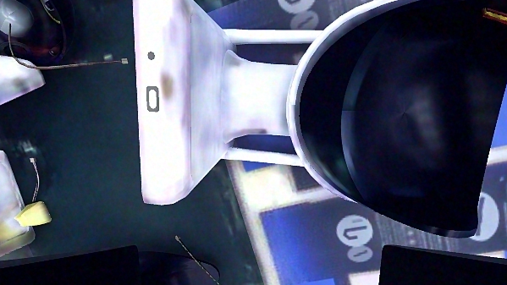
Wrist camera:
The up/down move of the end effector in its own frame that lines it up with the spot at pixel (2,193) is 49 millimetres down.
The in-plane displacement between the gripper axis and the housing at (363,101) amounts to 52 millimetres right and 42 millimetres up.
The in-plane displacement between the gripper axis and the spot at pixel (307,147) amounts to 26 millimetres right and 18 millimetres up.
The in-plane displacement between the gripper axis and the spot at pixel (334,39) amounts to 36 millimetres right and 70 millimetres up.
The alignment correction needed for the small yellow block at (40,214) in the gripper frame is 223 millimetres left and 72 millimetres down.
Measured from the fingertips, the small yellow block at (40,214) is 335 millimetres away.
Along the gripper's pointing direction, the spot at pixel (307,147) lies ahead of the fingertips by 95 millimetres.
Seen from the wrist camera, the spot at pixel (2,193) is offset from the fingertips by 257 millimetres left.
